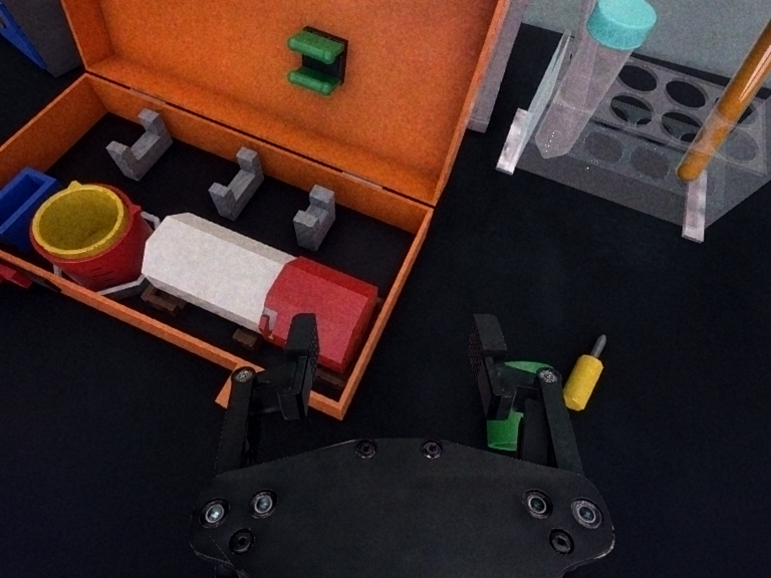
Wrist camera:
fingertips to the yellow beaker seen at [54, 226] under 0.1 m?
No.
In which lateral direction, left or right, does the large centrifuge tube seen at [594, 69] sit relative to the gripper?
right
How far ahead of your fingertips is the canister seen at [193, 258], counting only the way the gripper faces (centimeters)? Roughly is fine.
9
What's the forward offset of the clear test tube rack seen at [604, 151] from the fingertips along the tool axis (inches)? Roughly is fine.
9
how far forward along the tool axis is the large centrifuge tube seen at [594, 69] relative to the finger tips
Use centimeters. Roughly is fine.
18
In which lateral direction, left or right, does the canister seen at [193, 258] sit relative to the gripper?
left
